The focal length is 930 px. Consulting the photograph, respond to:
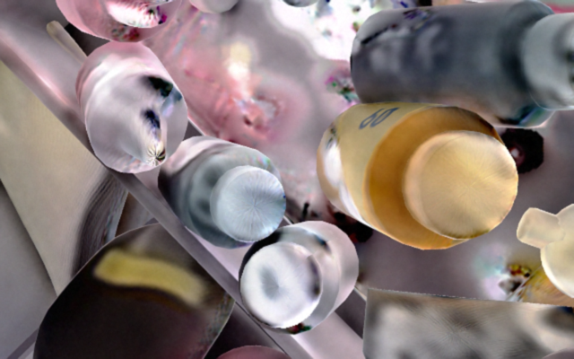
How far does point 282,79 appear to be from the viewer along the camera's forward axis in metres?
0.366

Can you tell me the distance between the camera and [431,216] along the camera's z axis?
254 millimetres

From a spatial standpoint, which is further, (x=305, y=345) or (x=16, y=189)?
(x=16, y=189)

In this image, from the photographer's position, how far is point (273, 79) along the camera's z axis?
1.199 ft

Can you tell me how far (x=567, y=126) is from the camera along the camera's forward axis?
1.223 ft

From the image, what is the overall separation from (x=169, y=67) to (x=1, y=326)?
145 millimetres

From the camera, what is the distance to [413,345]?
0.900ft

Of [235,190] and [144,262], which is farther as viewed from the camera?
[144,262]

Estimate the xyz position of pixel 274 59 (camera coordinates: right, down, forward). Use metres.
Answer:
(-0.005, -0.047, 0.365)

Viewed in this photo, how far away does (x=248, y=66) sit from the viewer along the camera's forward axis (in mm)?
365

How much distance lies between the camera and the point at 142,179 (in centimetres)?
30.6

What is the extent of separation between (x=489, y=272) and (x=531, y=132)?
0.192ft

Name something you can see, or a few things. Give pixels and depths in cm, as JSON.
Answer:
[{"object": "bluish-grey bottle", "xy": [230, 217], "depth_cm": 27.6}, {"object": "yellow bottle", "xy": [411, 188], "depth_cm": 25.8}, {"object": "whitish squeeze bottle", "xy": [128, 134], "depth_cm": 27.9}]

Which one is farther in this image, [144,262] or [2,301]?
[2,301]

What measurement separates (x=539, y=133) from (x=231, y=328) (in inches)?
5.80

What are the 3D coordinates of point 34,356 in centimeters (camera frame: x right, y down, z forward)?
(-8.9, 6.3, 32.9)

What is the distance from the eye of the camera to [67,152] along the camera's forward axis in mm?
399

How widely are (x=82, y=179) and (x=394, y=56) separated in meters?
0.165
